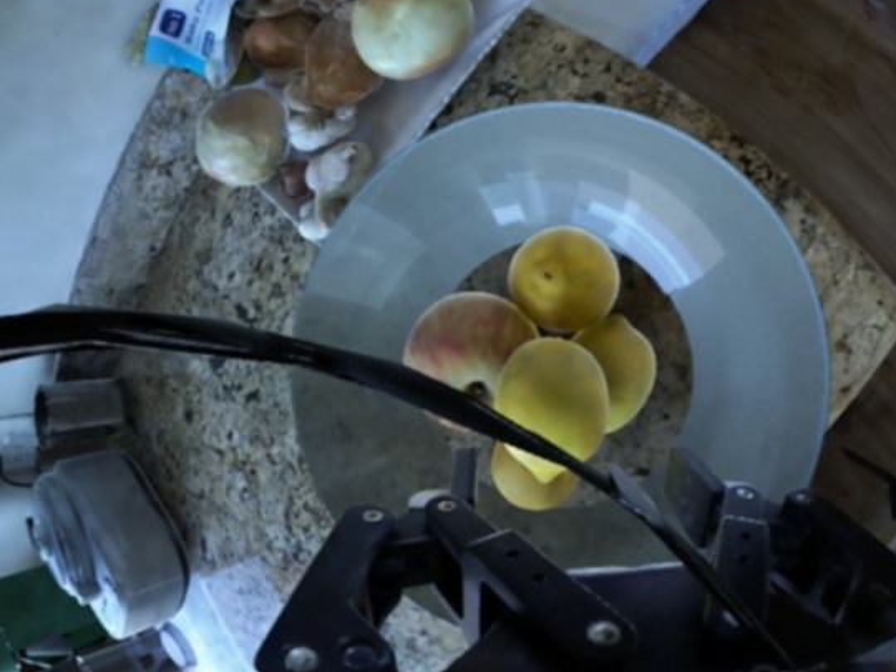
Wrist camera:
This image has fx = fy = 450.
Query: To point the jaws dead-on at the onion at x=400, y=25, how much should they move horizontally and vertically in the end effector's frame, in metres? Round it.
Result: Move the gripper 0.09 metres to the left and 0.24 metres up.
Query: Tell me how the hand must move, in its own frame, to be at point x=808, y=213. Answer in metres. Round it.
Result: The TCP reaches point x=808, y=213 after a tool-frame translation of 0.19 metres to the right, 0.12 metres up and 0.11 metres forward.
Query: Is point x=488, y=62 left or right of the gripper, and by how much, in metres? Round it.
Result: It comes to 0.03 metres to the left.
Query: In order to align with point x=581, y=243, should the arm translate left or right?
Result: Right, judging by the image.
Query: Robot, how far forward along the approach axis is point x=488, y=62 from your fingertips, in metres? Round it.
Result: 0.21 metres from the fingertips.
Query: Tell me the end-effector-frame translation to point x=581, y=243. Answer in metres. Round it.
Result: The TCP reaches point x=581, y=243 after a tool-frame translation of 0.02 metres to the right, 0.08 metres up and 0.08 metres forward.
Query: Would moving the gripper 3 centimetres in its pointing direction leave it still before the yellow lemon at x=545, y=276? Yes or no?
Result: Yes.
